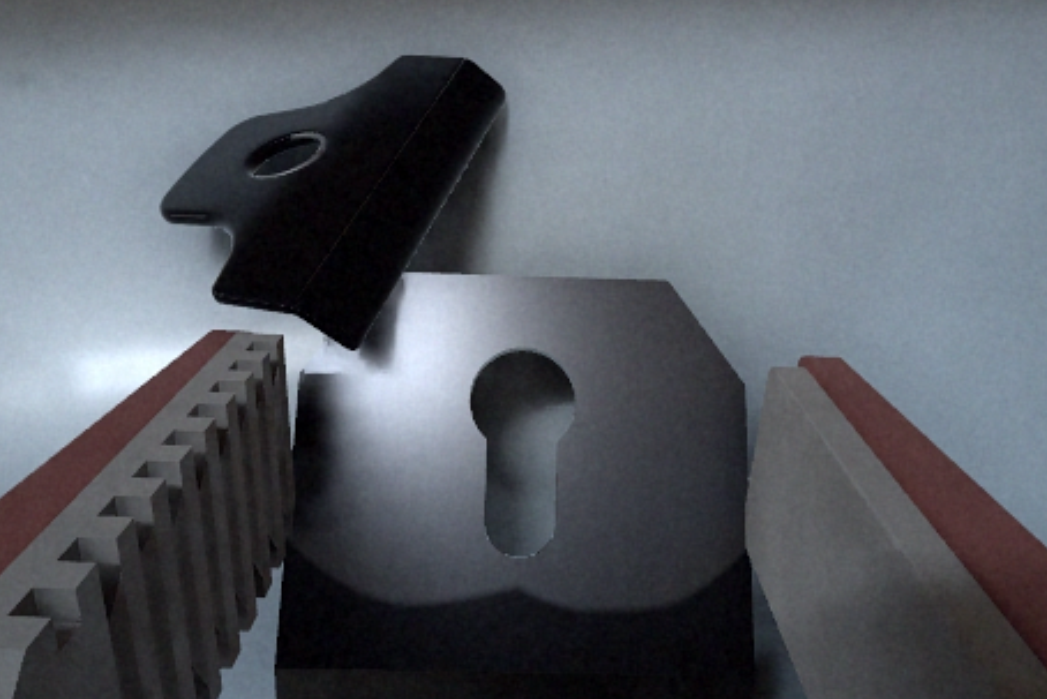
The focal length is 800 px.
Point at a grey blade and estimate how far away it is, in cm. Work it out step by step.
Pixel: (598, 637)
Edges: (295, 488), (746, 496)
Size in the image = sqrt((746 - 295)**2 + (496 - 488)**2) = 451 px
Physical size ~ 4.3 cm
Depth = focal length * physical size / size in the image = 800 * 4.3 / 451 = 7.6 cm
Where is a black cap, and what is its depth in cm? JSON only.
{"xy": [296, 227], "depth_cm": 7.8}
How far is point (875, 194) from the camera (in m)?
0.10
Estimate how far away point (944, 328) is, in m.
0.10
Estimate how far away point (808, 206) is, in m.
0.10
